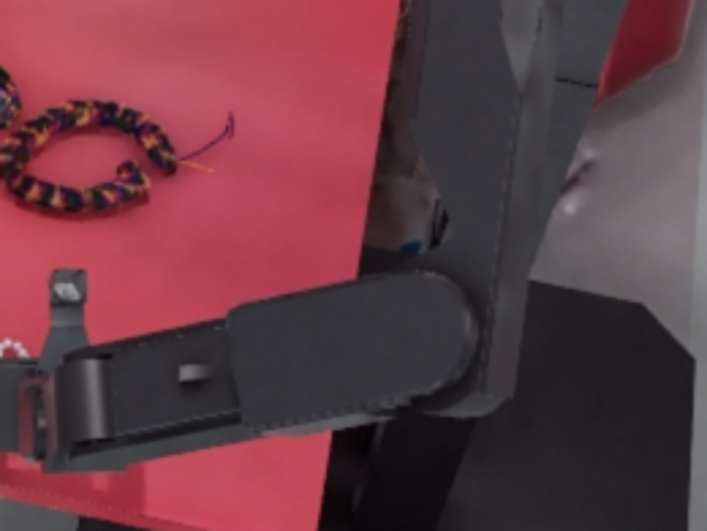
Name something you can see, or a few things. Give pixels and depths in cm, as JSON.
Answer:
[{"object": "multicoloured yarn ring", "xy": [14, 181], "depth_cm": 230.0}]

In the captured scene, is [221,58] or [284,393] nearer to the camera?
[284,393]

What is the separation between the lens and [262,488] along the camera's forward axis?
217.8cm

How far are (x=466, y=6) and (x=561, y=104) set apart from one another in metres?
0.459

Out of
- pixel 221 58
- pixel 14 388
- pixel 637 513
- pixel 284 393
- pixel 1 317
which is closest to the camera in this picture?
pixel 284 393

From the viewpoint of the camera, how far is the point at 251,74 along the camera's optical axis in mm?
2455

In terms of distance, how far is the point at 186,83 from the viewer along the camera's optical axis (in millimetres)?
2434

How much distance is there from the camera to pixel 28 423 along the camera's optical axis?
196.8 cm

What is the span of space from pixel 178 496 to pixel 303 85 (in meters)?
0.463

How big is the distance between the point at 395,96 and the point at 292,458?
114.0cm

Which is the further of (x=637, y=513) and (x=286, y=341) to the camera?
(x=637, y=513)

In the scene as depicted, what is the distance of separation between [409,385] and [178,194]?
626 mm

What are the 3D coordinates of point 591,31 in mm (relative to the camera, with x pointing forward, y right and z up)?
(2184, 187, 184)

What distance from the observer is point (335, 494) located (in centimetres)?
276.2

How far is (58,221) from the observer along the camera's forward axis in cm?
230.8

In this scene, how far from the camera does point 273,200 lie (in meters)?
2.368

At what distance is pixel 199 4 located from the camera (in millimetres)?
2498

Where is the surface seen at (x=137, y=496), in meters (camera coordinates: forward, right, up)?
(2.150, -0.168, -0.180)
